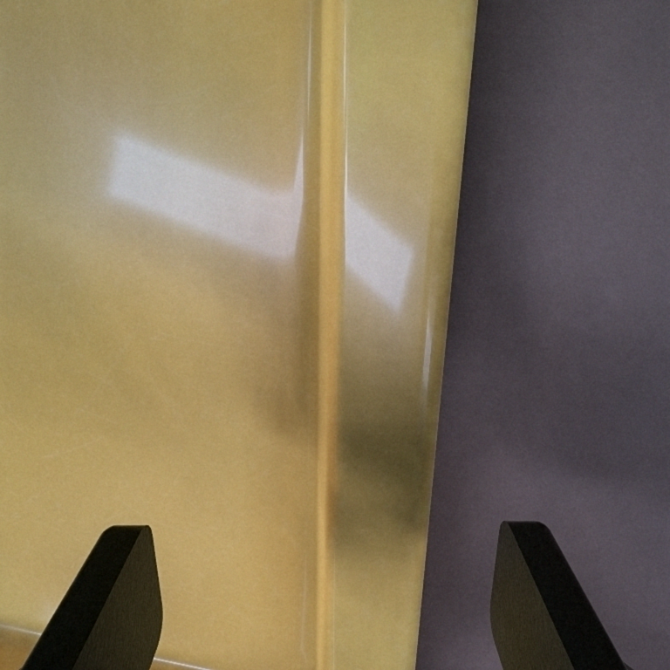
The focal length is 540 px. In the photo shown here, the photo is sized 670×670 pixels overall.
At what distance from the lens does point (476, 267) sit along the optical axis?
108 millimetres

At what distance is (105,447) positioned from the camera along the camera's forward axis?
0.455 feet

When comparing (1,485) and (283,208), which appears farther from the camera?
(1,485)

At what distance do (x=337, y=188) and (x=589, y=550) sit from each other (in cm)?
10.2

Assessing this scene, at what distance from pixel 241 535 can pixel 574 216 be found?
0.107m

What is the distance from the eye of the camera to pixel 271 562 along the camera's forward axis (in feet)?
0.460

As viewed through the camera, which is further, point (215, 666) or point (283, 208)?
point (215, 666)

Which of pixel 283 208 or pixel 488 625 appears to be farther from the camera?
pixel 488 625

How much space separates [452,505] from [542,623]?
6.2cm

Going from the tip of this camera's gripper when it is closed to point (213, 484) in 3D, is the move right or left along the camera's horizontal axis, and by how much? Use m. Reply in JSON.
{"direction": "left", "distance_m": 0.029}

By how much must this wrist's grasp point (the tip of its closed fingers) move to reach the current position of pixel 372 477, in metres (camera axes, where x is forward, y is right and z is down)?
(0.003, 0.008, -0.011)

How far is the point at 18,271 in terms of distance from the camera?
0.126m

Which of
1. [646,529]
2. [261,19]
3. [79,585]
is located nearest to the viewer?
[79,585]

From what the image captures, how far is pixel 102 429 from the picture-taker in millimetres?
137

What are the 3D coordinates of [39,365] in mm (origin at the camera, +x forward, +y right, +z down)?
(134, -73, 8)

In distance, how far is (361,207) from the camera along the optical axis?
0.251 ft

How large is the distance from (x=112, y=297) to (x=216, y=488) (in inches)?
2.07

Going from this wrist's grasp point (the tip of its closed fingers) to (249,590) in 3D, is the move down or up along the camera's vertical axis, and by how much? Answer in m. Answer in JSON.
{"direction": "down", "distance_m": 0.033}

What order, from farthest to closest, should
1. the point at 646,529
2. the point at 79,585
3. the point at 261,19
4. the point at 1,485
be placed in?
the point at 1,485 → the point at 646,529 → the point at 261,19 → the point at 79,585

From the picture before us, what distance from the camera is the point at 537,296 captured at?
107 mm

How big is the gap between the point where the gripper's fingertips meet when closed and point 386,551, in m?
0.013

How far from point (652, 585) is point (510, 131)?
0.345 ft

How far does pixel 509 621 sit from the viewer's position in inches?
3.05

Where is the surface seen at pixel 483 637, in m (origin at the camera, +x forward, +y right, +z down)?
(0.138, 0.038, 0.077)

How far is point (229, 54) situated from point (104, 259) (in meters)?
0.051

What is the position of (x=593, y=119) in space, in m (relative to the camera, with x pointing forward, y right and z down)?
(0.095, 0.045, -0.038)

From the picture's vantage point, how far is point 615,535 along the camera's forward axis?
121mm
